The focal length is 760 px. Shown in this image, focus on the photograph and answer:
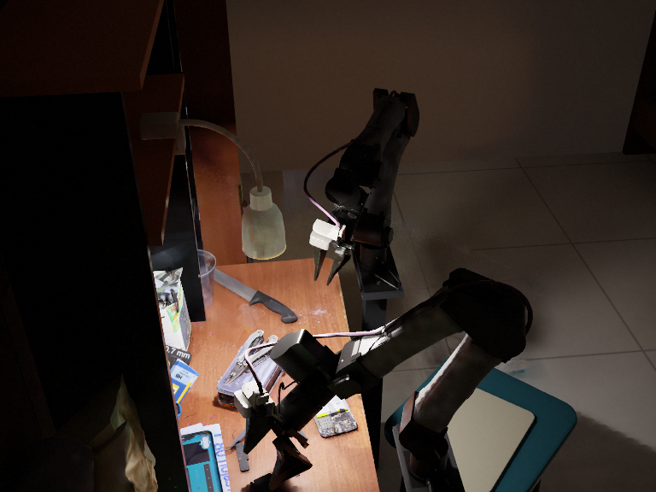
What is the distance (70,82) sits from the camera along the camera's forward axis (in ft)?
2.491

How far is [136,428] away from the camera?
1019 millimetres

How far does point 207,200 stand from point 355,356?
81.0 centimetres

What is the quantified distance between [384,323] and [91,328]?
103.5 centimetres

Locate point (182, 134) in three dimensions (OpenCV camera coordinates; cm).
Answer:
(-21.9, -16.7, 113.7)

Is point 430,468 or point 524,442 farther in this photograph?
point 524,442

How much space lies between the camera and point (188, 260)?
1.585 metres

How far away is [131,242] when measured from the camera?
2.962 feet

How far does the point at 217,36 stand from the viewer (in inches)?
64.63

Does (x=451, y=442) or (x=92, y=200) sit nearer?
(x=92, y=200)

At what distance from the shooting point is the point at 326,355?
4.020 feet

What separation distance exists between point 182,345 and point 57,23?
80.3 cm

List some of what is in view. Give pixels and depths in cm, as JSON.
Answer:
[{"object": "white paper sheet", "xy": [186, 430], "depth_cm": 141.7}, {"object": "teal rounded panel", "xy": [543, 453], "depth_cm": 166.4}, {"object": "knife", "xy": [288, 314], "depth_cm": 167.3}]

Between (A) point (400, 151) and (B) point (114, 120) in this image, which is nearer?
(B) point (114, 120)

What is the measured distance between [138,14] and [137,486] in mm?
588

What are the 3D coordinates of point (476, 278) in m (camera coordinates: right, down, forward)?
(0.218, 0.047, 1.114)

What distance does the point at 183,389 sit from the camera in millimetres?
1382

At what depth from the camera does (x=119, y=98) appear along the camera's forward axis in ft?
2.628
